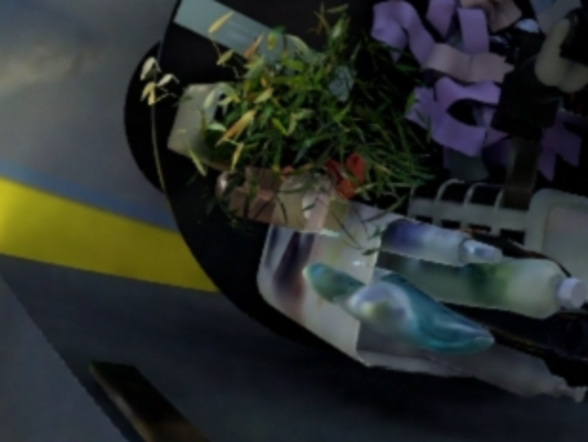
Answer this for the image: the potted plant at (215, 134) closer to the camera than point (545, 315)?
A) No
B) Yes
A

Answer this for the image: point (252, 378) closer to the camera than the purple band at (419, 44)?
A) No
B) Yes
B

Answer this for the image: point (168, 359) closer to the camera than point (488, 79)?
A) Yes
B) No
A

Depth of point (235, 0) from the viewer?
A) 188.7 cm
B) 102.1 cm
B

